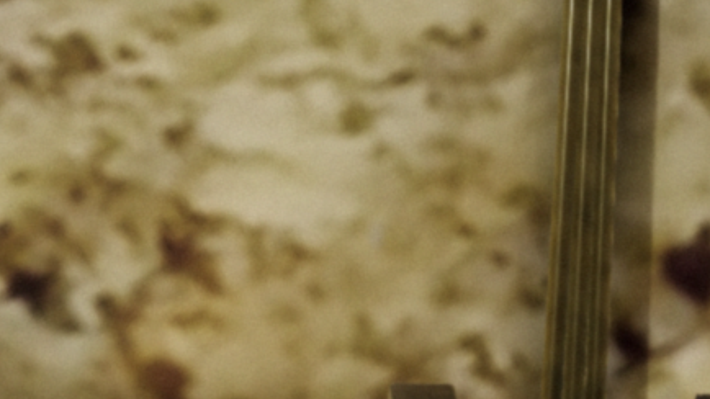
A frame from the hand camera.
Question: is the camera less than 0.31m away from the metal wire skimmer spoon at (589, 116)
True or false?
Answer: true

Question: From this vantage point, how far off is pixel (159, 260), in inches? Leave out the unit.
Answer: 7.9

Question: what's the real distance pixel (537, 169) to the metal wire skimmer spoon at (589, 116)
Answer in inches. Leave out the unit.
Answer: 0.6

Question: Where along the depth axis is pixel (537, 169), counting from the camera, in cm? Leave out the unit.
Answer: 20.2

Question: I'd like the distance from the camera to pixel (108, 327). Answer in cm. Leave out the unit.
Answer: 20.1

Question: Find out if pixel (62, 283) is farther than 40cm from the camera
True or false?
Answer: false

